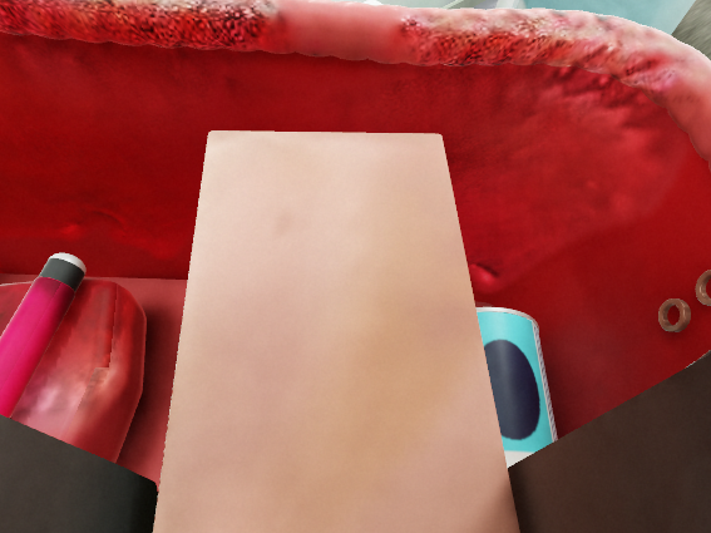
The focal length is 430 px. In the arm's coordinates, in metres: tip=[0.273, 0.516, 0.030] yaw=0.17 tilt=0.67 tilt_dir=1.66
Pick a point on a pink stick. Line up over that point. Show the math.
Pink stick: at (14, 344)
Spot straight below the gripper: (318, 518)
Error right in the picture ~ -0.125 m
Error up in the picture ~ 0.063 m
Picture right, in the arm's axes = (cos(yaw), sin(yaw)) = (cos(0.17), sin(0.17)) = (0.986, 0.169)
Picture up, in the arm's axes = (-sin(yaw), cos(yaw)) = (-0.169, 0.986)
Move = error right * picture right + error up * picture up = -0.125 * (0.986, 0.169) + 0.063 * (-0.169, 0.986) = (-0.134, 0.041) m
New position = tip + move = (0.273, 0.516) + (-0.134, 0.041) = (0.139, 0.557) m
Length of the move = sqrt((-0.134)**2 + 0.041**2) = 0.140 m
Lined up already (within 0.02 m)? 0.140 >= 0.02, so no
